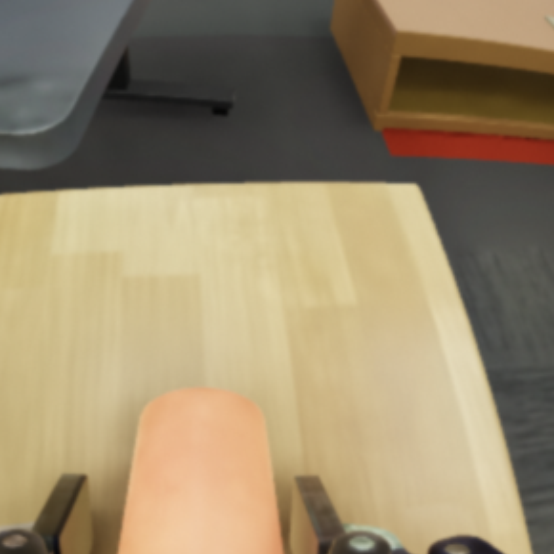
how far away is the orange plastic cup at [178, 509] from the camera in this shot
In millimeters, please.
It's about 118mm away.
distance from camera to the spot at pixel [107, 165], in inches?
About 52.0in from the camera.
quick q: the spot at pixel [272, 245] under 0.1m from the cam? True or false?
False.
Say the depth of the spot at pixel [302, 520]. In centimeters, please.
The camera is 13.3cm from the spot at pixel [302, 520].
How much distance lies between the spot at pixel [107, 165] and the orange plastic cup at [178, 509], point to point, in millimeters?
Around 1295mm.
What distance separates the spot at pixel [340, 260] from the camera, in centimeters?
Looks like 21.7cm.
